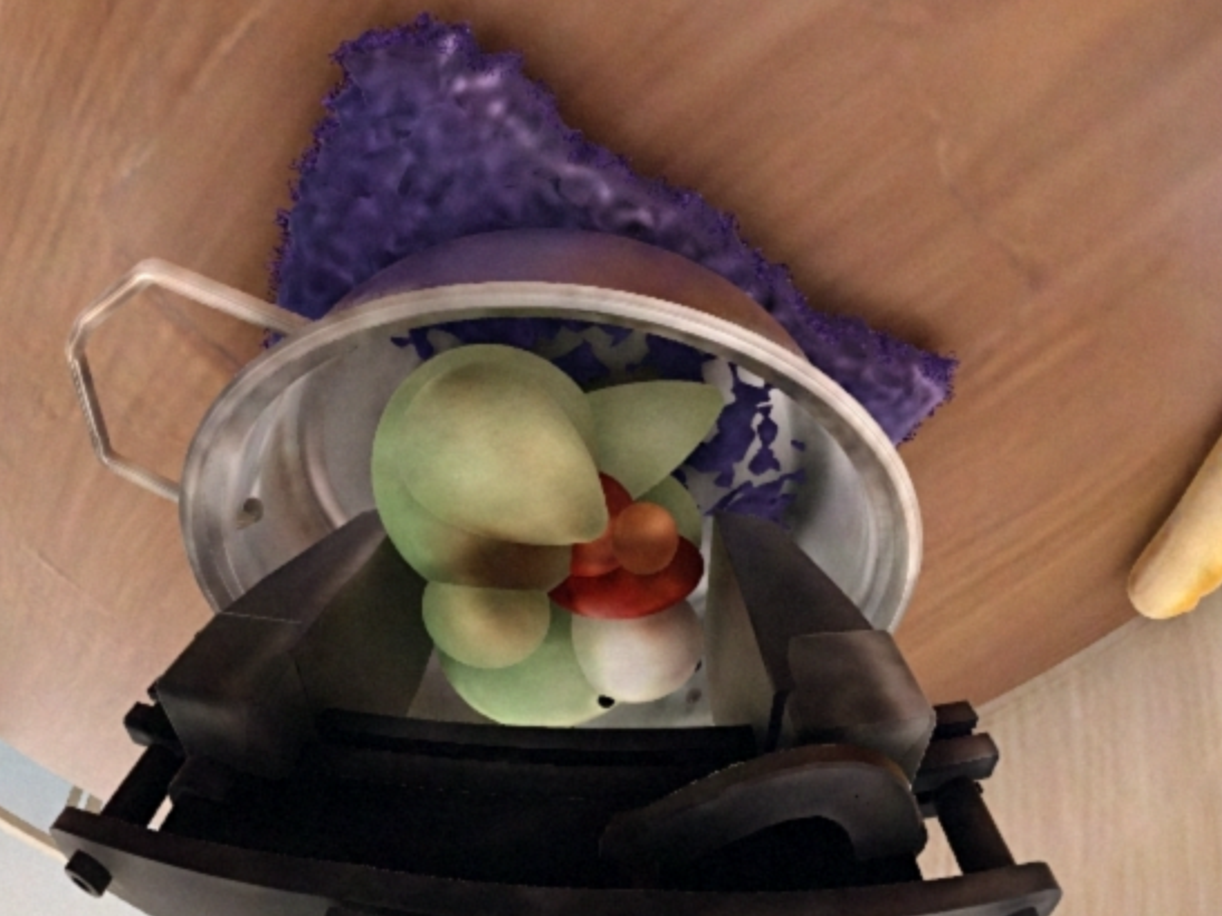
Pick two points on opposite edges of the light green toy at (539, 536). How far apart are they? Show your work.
True size: about 4.0 cm
Edges: (384, 524), (698, 550)
Apparent size = sqrt((698 - 384)^2 + (550 - 524)^2) = 315 px
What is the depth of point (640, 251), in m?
0.075
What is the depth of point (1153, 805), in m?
0.133
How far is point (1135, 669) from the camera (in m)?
0.166
